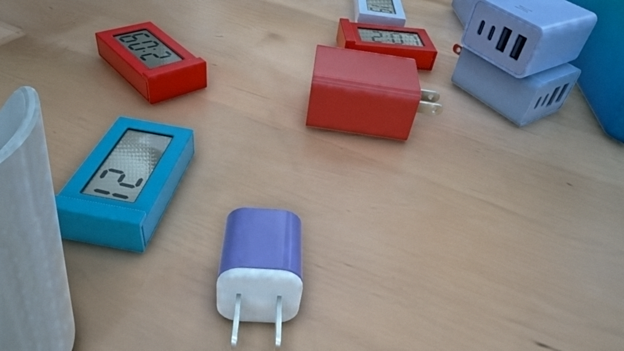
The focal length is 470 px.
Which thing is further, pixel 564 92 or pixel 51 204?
pixel 564 92

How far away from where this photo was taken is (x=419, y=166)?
9.23 inches

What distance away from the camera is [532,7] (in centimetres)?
25.7

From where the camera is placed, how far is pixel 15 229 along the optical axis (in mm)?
91

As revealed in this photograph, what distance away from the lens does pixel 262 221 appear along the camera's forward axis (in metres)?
0.157

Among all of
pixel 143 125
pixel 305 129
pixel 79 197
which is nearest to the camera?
pixel 79 197

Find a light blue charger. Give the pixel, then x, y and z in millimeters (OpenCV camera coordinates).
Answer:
(522, 47), at (110, -67, 248)

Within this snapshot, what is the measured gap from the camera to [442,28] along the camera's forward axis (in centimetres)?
36.9

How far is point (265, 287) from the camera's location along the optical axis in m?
0.145

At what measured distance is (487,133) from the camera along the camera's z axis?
0.869 feet

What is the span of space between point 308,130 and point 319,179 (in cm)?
3.7

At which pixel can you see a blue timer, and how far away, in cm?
(119,217), 16.4 cm

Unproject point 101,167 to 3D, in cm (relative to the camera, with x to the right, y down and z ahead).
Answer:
(-8.3, -0.3, 18.6)

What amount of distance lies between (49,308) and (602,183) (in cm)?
25.1

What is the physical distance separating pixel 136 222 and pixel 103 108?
0.323ft

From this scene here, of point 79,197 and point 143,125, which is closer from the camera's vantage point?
point 79,197

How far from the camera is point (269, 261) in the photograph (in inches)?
5.73

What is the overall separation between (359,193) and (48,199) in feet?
0.449

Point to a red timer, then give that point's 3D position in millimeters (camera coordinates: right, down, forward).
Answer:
(165, 71), at (-74, -52, 238)

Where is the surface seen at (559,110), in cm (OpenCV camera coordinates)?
(15.5, -4.1, 29.5)
